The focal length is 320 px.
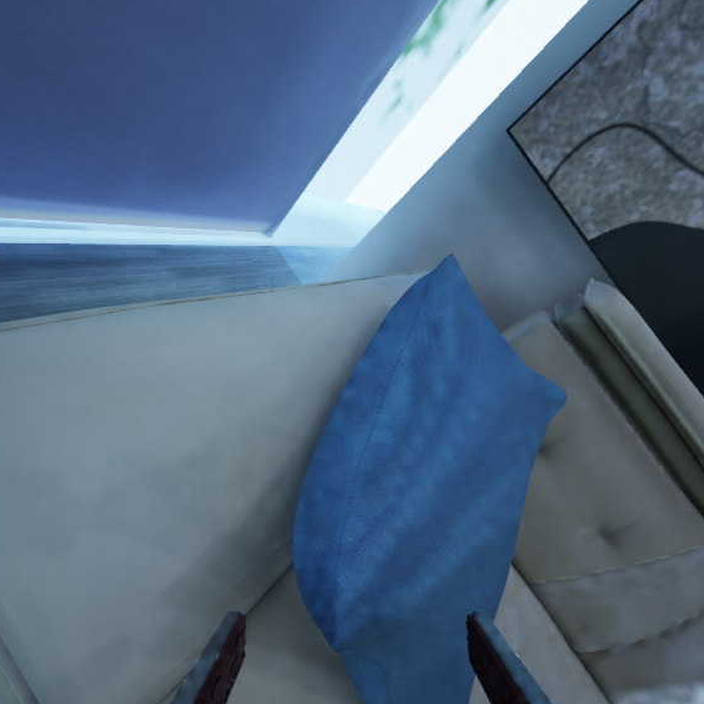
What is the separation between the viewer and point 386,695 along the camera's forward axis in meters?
0.232

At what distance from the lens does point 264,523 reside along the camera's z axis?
255 millimetres

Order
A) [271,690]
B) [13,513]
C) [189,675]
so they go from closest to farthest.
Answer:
[189,675] → [13,513] → [271,690]

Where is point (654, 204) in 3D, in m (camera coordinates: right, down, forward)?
(0.645, -0.312, 0.715)

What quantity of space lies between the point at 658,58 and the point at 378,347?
868 mm

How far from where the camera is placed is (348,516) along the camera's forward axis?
151 mm

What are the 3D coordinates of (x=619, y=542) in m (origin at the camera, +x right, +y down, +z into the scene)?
(0.511, 0.367, 0.609)

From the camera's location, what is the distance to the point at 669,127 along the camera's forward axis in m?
0.680

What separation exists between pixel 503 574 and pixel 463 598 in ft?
0.281

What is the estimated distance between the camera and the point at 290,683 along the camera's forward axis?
27.6 cm

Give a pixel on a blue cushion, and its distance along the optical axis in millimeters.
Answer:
(436,456), 204 millimeters

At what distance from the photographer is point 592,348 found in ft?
2.163

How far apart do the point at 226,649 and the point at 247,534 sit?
0.151 metres

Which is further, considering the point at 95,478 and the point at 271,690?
the point at 271,690

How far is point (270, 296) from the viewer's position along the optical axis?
373mm

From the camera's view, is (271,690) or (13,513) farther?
(271,690)

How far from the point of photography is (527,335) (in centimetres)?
66.5

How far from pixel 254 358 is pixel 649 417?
770 millimetres
